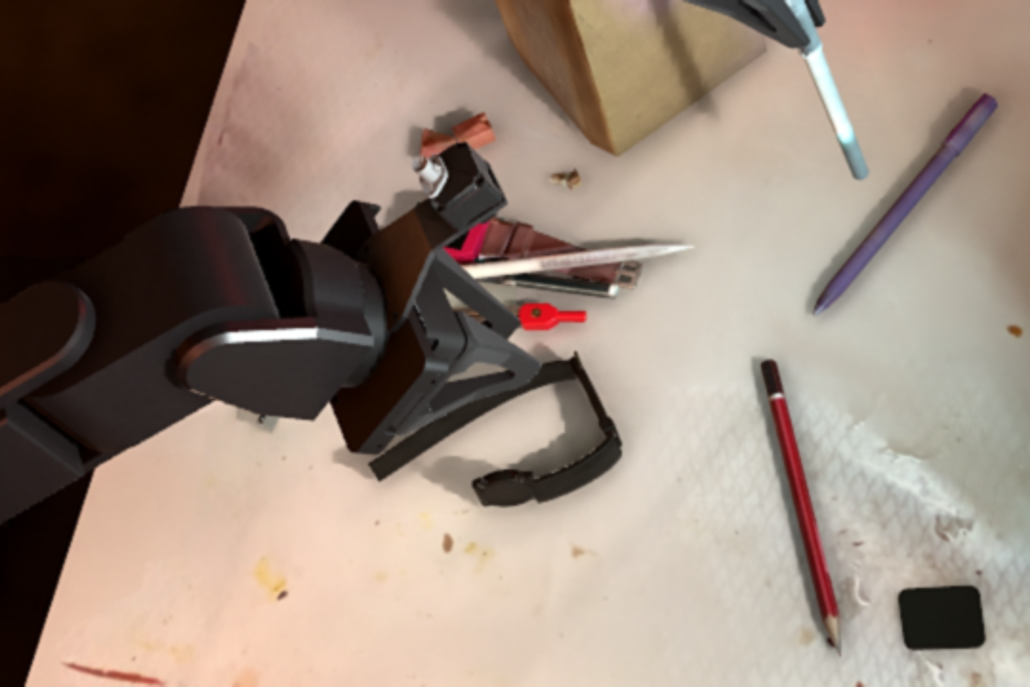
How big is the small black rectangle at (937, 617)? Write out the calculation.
Physical size ≈ 3.8 cm
Opposite edges: (900, 619), (982, 616)
Size in pixels = √((982 - 900)² + (619 - 616)²) = 82 px
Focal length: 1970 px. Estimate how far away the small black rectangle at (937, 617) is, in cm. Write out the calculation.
Depth = focal length · physical size / size in pixels = 1970 · 3.8 / 82 = 91.3 cm
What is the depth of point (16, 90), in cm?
234.2
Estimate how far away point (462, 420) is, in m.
1.062
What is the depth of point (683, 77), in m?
1.116
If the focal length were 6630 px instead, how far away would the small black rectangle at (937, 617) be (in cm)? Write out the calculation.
Depth = focal length · physical size / size in pixels = 6630 · 3.8 / 82 = 307.2 cm
